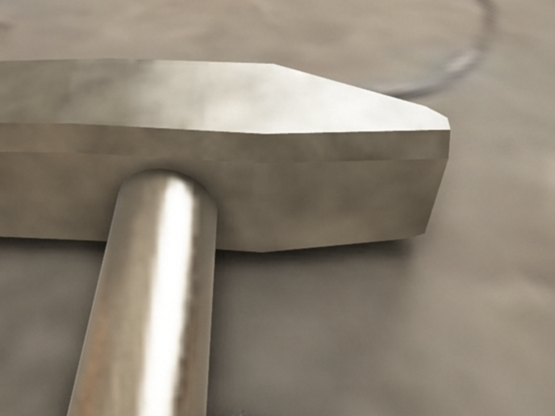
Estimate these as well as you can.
Prompt: If you measured straight from the silver hammer seen at (306, 172) to the point at (194, 351) with a ruler, what would you get? Reply in plain English.
Response: About 3.1 centimeters, straight-line.

Prompt: Which is closer to where the photo was taken from, the point at (213, 37) or the point at (12, 371)? Reply in plain English.
Response: Closer: the point at (12, 371)

Prompt: Where along the depth axis is the silver hammer seen at (306, 172), counting from the camera? Reply in plain English.
Response: Roughly 8.1 centimeters.

Prompt: Could you estimate how far the point at (207, 249) is from the camera? Reply in plain English.
Response: The camera is 7.6 centimeters from the point at (207, 249).

Prompt: What is the distance between the camera and the point at (113, 126)? Reply in plain English.
Response: I'd say 7.9 centimeters.

Prompt: Distance from camera to the point at (24, 118): does it exceed 12 centimeters?
Response: No.

Prompt: does the camera sit more than 10 centimeters from the point at (194, 351)
Response: No.

Prompt: Quick one: depth of the point at (152, 197)? Reply in plain English.
Response: The depth is 7.6 centimeters.

